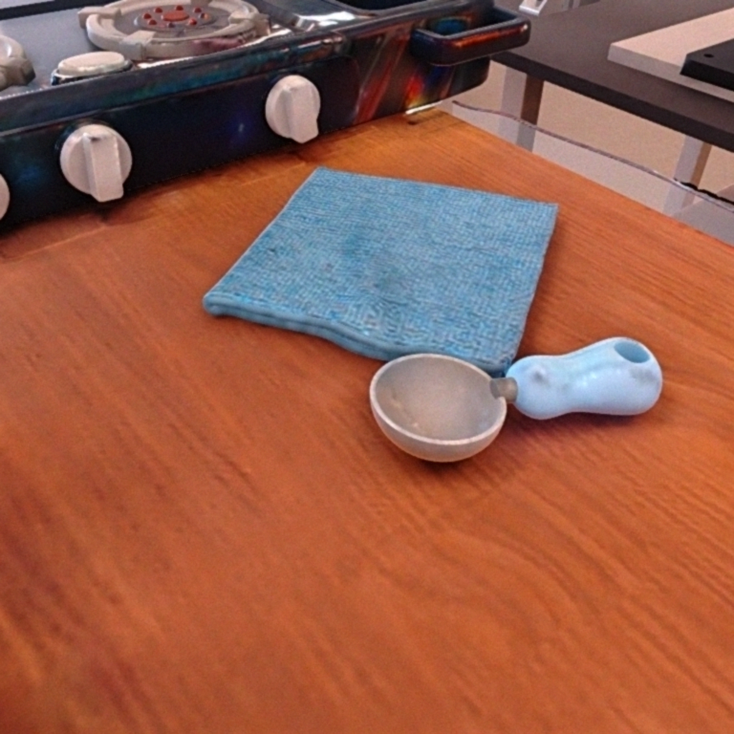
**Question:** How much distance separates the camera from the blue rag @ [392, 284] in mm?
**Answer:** 243 millimeters

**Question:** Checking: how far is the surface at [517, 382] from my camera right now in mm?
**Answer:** 195 millimeters

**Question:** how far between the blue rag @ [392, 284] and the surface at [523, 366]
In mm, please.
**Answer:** 64 millimeters

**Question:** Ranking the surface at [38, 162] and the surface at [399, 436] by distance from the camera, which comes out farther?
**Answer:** the surface at [38, 162]

